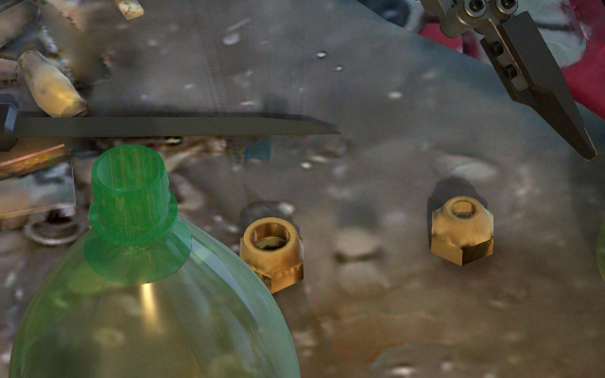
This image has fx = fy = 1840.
3D distance between the point at x=60, y=212 and the dark handled knife at x=223, y=125: 8 cm
camera-to-dark handled knife at x=223, y=125 distance: 78 cm
distance between the yellowish tapered chunk at x=37, y=77 and the point at x=31, y=182: 7 cm
